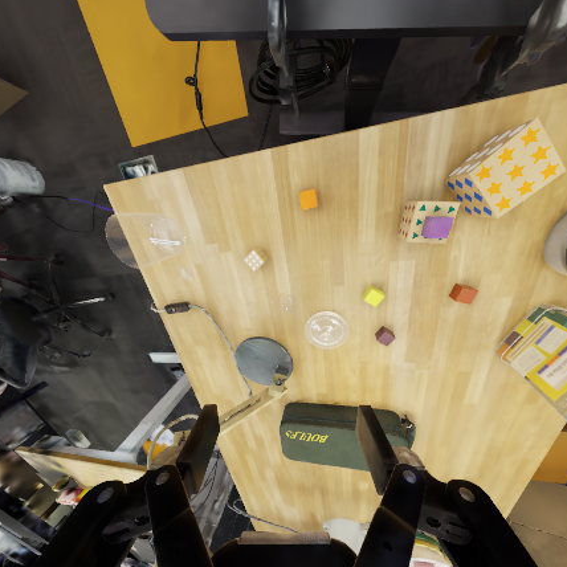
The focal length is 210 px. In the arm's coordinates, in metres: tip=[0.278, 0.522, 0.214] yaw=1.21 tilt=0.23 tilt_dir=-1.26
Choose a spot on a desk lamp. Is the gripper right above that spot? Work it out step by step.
Desk lamp: at (255, 353)
Spot straight below the gripper: (318, 272)
Gap right in the picture ~ -0.142 m
Gap up in the picture ~ -0.203 m
Picture right, in the arm's axes = (cos(yaw), sin(yaw)) = (cos(1.21), sin(1.21)) = (0.353, 0.936)
Picture up, in the arm's axes = (-sin(yaw), cos(yaw)) = (-0.936, 0.353)
Move = gap right * picture right + gap up * picture up = -0.142 * (0.353, 0.936) + (-0.203) * (-0.936, 0.353) = (0.140, -0.205) m
New position = tip + move = (0.278, 0.522) + (0.140, -0.205) = (0.418, 0.317) m
Length of the move = sqrt(0.140**2 + (-0.205)**2) = 0.248 m
Lined up (within 0.02 m)? 0.248 >= 0.02, so no
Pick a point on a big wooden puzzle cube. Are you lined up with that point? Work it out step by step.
Big wooden puzzle cube: at (515, 150)
Spot straight below the gripper: (318, 272)
Gap right in the picture ~ 0.215 m
Gap up in the picture ~ 0.171 m
Picture right, in the arm's axes = (cos(yaw), sin(yaw)) = (cos(1.21), sin(1.21)) = (0.353, 0.936)
Picture up, in the arm's axes = (-sin(yaw), cos(yaw)) = (-0.936, 0.353)
Move = gap right * picture right + gap up * picture up = 0.215 * (0.353, 0.936) + 0.171 * (-0.936, 0.353) = (-0.084, 0.262) m
New position = tip + move = (0.278, 0.522) + (-0.084, 0.262) = (0.194, 0.784) m
Length of the move = sqrt((-0.084)**2 + 0.262**2) = 0.275 m
Lined up (within 0.02 m)? 0.275 >= 0.02, so no
